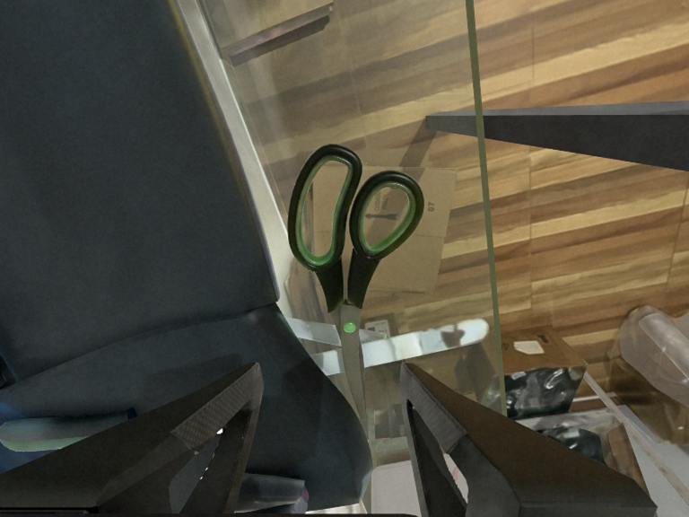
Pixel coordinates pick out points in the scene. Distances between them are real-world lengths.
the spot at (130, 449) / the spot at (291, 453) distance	0.208 metres
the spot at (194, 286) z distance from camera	0.183 metres
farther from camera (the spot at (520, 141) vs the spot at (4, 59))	the spot at (520, 141)
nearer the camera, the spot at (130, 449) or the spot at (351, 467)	the spot at (130, 449)
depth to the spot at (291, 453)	0.232 metres
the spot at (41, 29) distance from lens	0.131 metres
